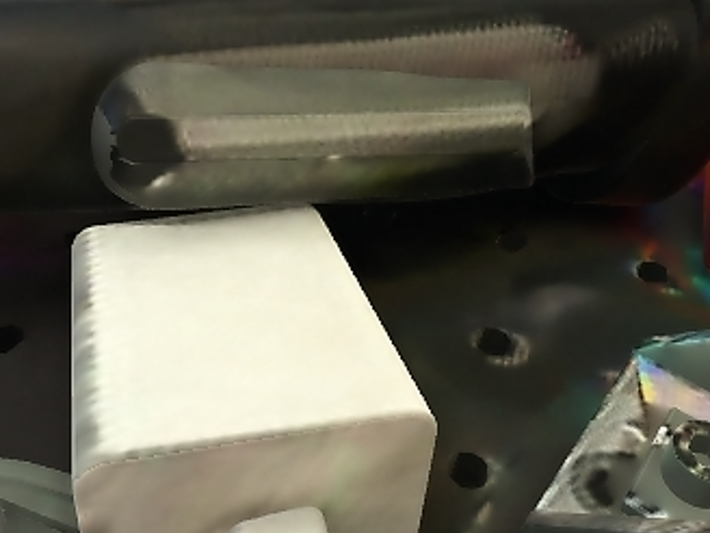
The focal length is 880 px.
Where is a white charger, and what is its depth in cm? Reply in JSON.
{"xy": [165, 393], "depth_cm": 9.3}
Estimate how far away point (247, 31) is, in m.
0.123
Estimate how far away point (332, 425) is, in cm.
8.9
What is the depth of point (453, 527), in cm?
11.8
